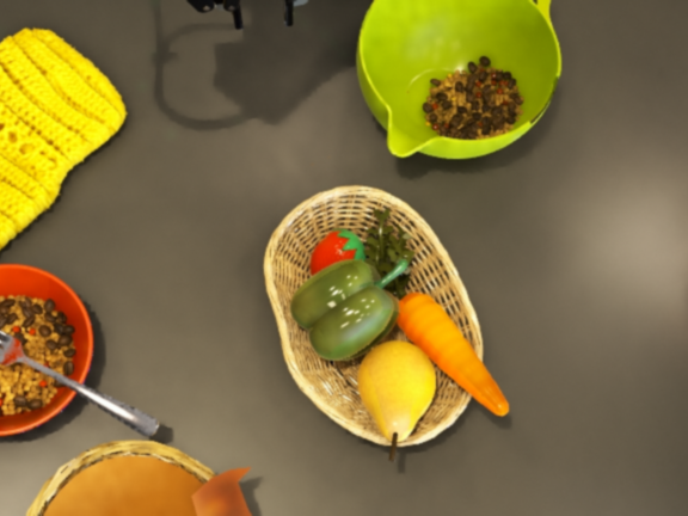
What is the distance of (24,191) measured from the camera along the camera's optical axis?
2.770 feet

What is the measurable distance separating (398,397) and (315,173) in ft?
0.82

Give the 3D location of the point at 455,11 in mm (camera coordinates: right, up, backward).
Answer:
(109, 240, -943)

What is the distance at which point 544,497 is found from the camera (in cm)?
83.1

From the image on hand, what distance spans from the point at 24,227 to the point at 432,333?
370 mm

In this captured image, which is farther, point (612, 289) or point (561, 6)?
point (561, 6)

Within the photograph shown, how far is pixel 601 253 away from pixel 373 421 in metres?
0.28

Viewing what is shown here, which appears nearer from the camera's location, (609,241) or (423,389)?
(423,389)

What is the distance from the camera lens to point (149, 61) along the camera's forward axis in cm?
93.3

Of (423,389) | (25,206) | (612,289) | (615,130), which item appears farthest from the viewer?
(615,130)

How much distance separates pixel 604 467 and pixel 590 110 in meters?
0.35

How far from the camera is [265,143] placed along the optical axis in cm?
91.7

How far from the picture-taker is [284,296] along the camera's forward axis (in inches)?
32.39

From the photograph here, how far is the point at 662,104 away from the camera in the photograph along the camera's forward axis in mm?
985

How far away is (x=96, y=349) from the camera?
0.83 meters

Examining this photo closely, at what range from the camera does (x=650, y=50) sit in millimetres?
1007

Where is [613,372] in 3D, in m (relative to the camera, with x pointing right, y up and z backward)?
(0.243, -0.103, -0.878)
